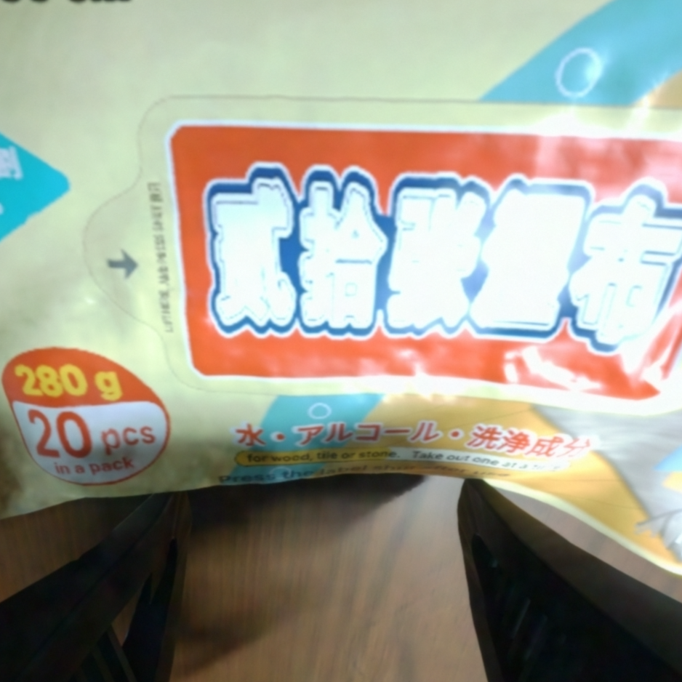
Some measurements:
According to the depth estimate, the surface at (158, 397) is 3.2 inches from the camera.
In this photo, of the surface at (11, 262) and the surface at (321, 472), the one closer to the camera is the surface at (11, 262).
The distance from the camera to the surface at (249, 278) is 2.8 inches.
